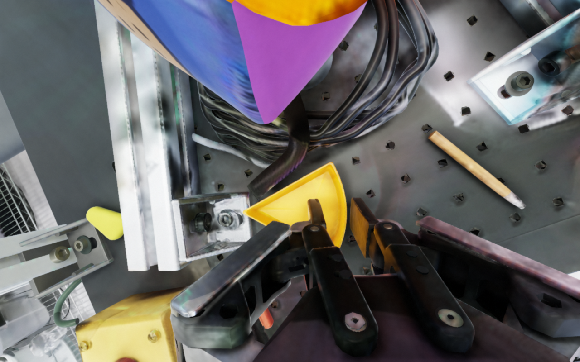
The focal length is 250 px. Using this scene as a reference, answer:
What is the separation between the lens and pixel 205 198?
0.172m

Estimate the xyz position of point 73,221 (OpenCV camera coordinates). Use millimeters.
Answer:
(-206, 39, 242)

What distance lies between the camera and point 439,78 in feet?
0.548

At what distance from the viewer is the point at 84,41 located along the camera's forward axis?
8.90 inches

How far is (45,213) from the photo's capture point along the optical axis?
112.4 cm

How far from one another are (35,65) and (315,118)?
275 mm

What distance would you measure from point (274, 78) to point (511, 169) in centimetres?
17.3

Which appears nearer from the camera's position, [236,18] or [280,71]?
[236,18]

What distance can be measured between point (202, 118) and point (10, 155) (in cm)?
67.3

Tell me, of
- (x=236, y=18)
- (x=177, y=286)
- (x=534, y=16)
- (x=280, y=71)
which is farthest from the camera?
(x=177, y=286)

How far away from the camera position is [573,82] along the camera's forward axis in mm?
145

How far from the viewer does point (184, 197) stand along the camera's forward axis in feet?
0.586

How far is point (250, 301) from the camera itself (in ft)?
0.341

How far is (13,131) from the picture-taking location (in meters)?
0.525

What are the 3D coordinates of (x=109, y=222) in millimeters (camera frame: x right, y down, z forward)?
(-158, 37, 222)

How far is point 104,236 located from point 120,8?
23.5cm

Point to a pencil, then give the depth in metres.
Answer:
(480, 172), 0.160 metres

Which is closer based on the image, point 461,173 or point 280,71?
point 280,71
